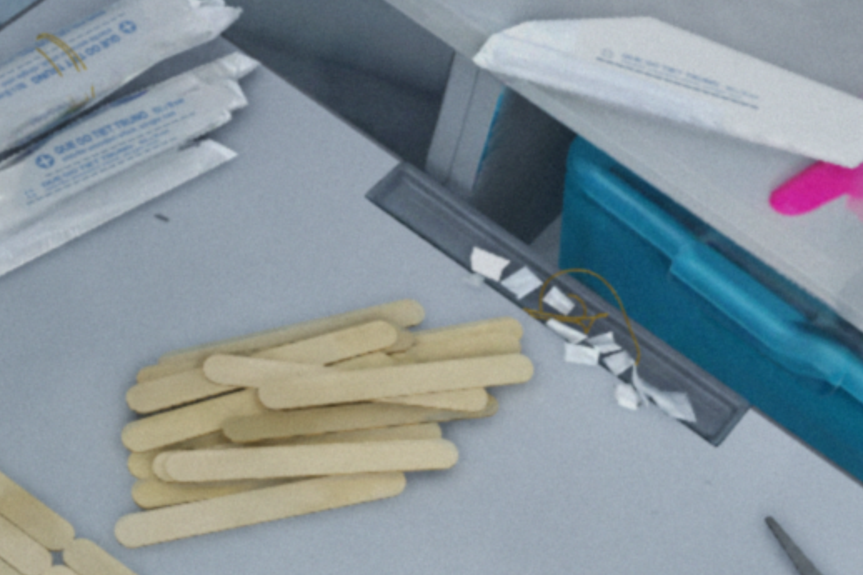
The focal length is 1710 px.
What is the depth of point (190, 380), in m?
0.874
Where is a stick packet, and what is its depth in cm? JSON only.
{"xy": [129, 137], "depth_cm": 94.4}
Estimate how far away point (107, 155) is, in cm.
93.4
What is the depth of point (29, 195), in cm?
91.1
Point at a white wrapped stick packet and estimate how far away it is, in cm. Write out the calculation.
Location: (109, 62)
Edges: (53, 31), (91, 106)
Apparent size = sqrt((91 - 53)**2 + (106 - 31)**2) = 84 px
Real size ~ 4.5 cm
Distance from the camera = focal length * real size / apparent size = 1710 * 4.5 / 84 = 91.6 cm
